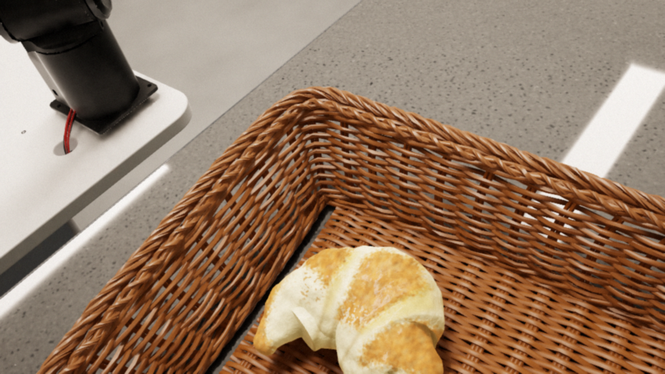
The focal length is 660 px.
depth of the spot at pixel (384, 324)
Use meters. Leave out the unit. 0.287
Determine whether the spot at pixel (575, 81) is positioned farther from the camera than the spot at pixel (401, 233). yes
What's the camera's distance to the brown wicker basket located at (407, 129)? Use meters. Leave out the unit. 0.362
